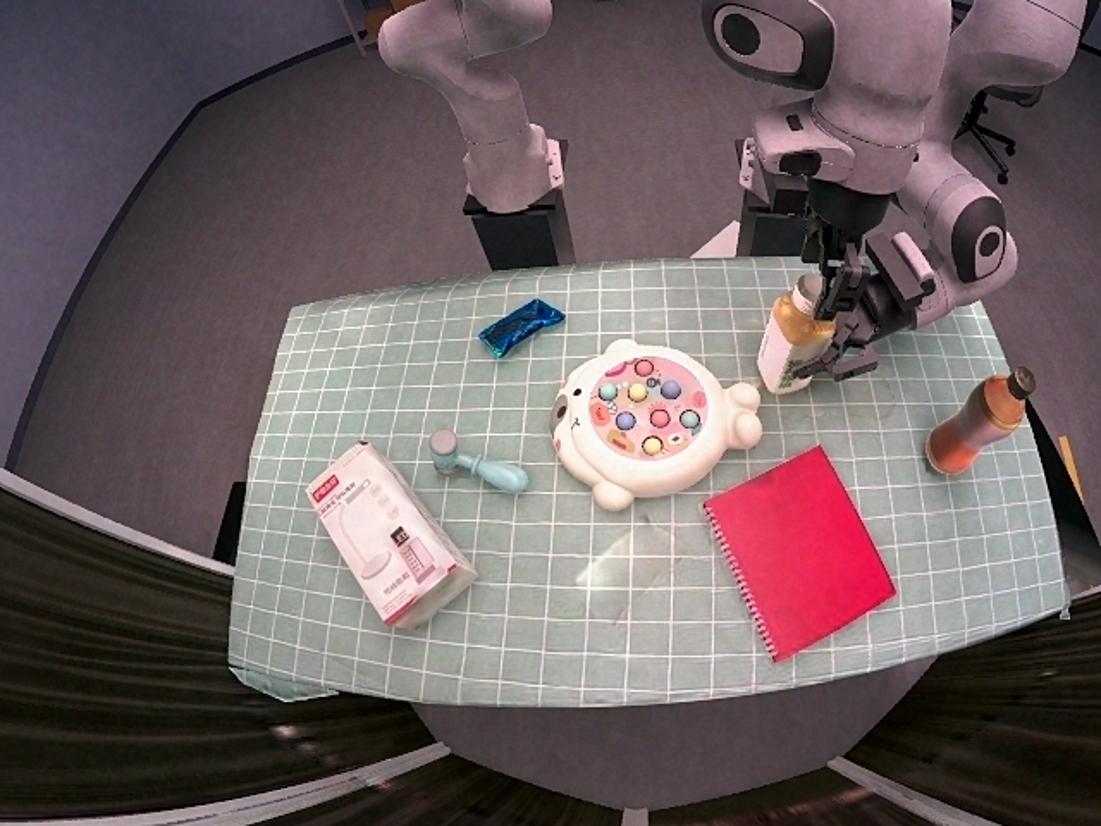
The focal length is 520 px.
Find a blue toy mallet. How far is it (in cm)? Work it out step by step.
Pixel: (444, 458)
Opposite edges: (428, 442), (518, 492)
Span in the image = √((518 − 428)² + (492 − 442)²) = 103 px
Actual span ≈ 12.3 cm
Depth = focal length × actual span / span in the image = 520 × 12.3 / 103 = 62.1 cm
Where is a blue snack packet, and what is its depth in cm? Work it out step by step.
Pixel: (535, 320)
Opposite edges: (488, 345), (552, 307)
Span in the image = √((552 − 488)² + (345 − 307)²) = 74 px
Actual span ≈ 10.9 cm
Depth = focal length × actual span / span in the image = 520 × 10.9 / 74 = 76.6 cm
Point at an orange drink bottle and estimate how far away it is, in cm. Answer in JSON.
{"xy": [972, 434], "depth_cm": 44.6}
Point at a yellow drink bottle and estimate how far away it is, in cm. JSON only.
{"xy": [792, 336], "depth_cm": 51.3}
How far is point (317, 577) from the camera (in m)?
0.632
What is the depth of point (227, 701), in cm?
61.8
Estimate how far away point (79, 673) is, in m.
0.386
